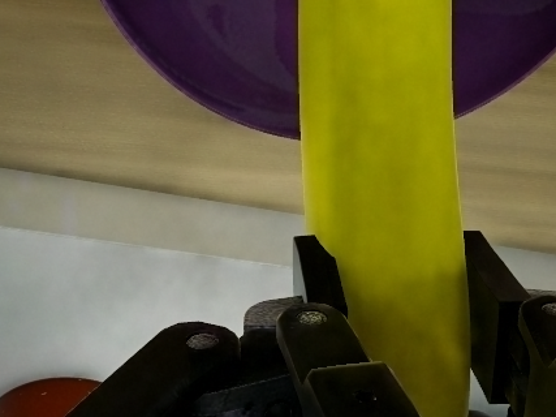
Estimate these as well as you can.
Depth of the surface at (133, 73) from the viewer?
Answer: 29.9 cm
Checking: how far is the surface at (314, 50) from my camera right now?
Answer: 17.4 cm
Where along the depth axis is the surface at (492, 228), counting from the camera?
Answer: 35.9 cm
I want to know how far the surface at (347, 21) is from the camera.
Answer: 16.2 cm
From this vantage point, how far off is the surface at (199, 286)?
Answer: 31.7 cm
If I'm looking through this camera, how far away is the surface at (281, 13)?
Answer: 26.7 cm
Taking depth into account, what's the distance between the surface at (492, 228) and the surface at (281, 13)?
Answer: 15.8 cm
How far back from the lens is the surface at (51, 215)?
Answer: 30.4 cm
